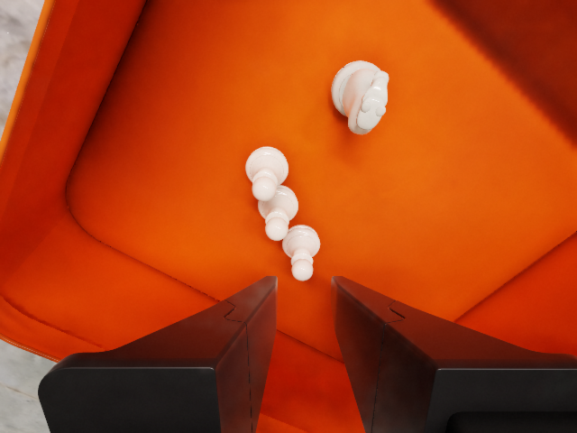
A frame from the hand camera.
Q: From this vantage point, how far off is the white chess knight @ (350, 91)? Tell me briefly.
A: 109 mm or so.
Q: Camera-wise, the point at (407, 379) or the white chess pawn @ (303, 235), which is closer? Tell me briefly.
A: Should be the point at (407, 379).
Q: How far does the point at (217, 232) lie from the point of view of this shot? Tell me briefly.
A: Roughly 153 mm.
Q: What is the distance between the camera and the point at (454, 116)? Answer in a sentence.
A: The depth is 127 mm.
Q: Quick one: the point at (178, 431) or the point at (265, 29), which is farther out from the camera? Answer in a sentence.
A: I think the point at (265, 29).
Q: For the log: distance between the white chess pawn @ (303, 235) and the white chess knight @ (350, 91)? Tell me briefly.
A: Roughly 60 mm.
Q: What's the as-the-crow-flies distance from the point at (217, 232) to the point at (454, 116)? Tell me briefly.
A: 102 mm or so.
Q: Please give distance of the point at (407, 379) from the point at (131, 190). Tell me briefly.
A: ~121 mm
